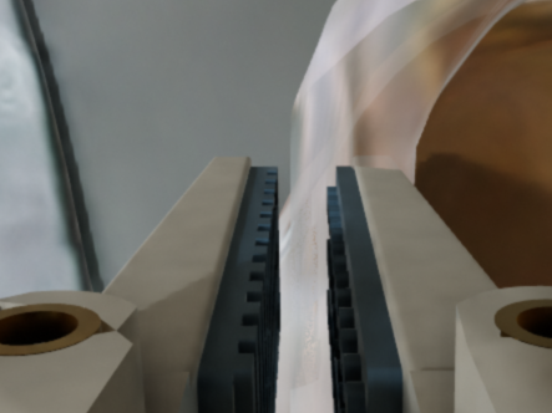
In this picture, how far from the camera is the point at x=452, y=108? Answer in a sentence.

It's roughly 5.2 inches from the lens.

Which one is more distant from the lens: the point at x=551, y=103 or the point at x=61, y=157? Answer in a sentence.

The point at x=61, y=157 is the more distant one.

Give the depth of the point at x=123, y=10 relative to the camera. Tell me briefly.

Roughly 10.2 inches.

What's the as-the-crow-flies distance from the point at x=452, y=108 to the point at x=414, y=255? Tell me briefly.

About 2.7 inches apart.

From the camera's point of view, is the point at x=400, y=249 or the point at x=162, y=64 farther away? Answer in a sentence.

The point at x=162, y=64 is the farther one.

